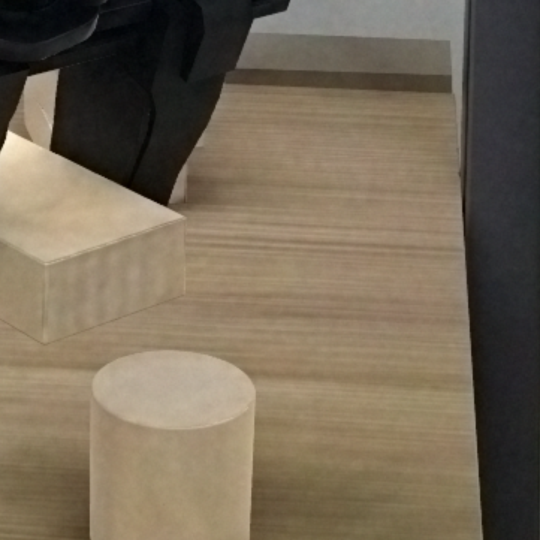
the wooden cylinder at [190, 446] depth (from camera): 374 millimeters
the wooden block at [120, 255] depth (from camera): 361 millimeters
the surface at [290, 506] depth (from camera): 410 millimeters
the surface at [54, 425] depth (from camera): 434 millimeters
